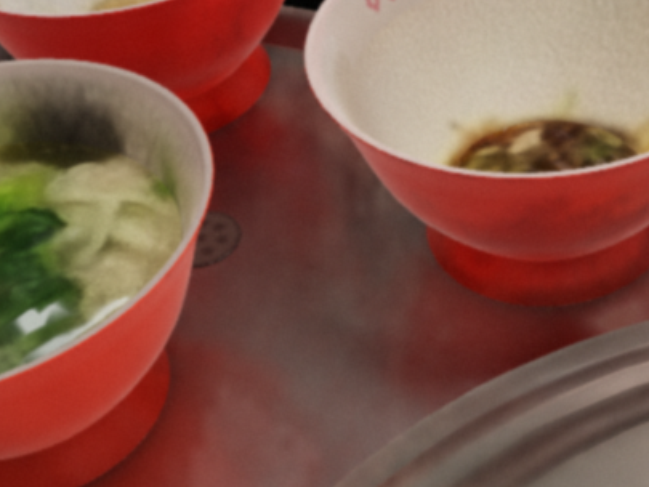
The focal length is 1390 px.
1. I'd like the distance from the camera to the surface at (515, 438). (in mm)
About 442 millimetres
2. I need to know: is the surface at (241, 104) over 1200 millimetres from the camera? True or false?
False
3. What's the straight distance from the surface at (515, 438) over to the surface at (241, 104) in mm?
About 288 millimetres
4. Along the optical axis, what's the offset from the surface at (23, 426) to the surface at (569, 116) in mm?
About 141 millimetres
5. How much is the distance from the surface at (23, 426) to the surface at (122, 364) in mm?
About 37 millimetres
